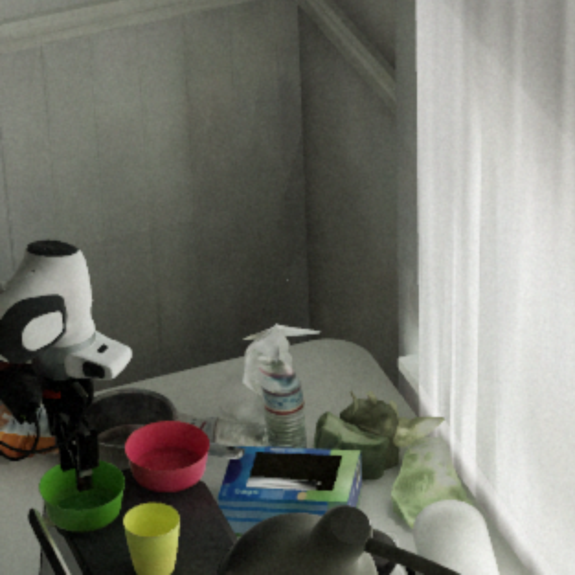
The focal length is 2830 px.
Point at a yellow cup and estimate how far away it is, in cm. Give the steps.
Location: (160, 546)
Edge pixels: (127, 539), (178, 539)
Size in pixels = 178 - 127 = 51 px
Actual size: about 6.8 cm
Depth = focal length * actual size / size in pixels = 2830 * 6.8 / 51 = 377.3 cm
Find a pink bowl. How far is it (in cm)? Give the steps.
Location: (164, 458)
Edge pixels: (127, 456), (207, 456)
Size in pixels = 207 - 127 = 80 px
Actual size: about 11.4 cm
Depth = focal length * actual size / size in pixels = 2830 * 11.4 / 80 = 403.3 cm
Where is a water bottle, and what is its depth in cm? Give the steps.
Location: (281, 427)
Edge pixels: (264, 408), (304, 401)
Size in pixels = sqrt((304 - 264)^2 + (408 - 401)^2) = 41 px
Actual size: about 6.2 cm
Depth = focal length * actual size / size in pixels = 2830 * 6.2 / 41 = 428.0 cm
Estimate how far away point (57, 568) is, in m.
3.847
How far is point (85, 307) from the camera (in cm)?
372.5
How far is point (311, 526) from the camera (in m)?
3.251
